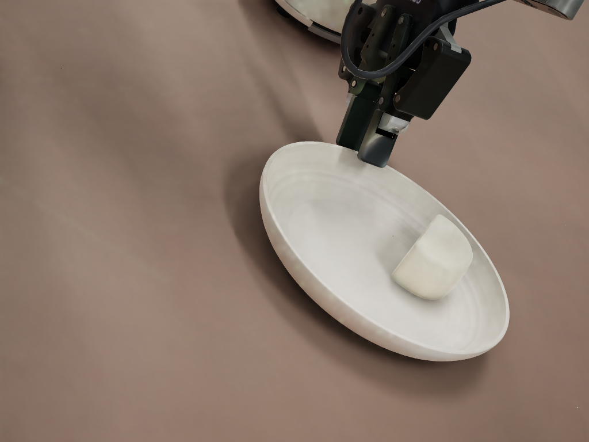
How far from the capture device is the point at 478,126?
60.87 inches

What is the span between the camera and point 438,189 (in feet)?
4.670

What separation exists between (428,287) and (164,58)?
0.840 feet

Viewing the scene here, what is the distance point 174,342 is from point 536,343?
340 mm

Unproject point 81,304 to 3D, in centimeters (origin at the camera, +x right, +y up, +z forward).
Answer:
(-12.3, -4.8, 107.2)

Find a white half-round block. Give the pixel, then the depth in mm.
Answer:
[441,268], 1258 mm

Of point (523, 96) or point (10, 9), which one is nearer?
point (10, 9)

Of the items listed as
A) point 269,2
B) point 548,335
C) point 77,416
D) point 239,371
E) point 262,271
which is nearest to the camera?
point 77,416

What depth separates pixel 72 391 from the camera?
3.317 ft

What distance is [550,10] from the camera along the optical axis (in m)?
1.305

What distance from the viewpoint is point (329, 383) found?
1150 mm

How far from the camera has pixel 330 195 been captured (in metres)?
1.309

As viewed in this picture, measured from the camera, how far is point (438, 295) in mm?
1275

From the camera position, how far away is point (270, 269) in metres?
1.209

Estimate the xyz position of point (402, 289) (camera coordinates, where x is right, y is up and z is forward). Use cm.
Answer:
(7.4, -4.7, 127.2)

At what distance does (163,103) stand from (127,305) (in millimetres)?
235

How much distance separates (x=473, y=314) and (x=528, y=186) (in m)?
0.253

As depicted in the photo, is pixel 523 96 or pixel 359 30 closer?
pixel 359 30
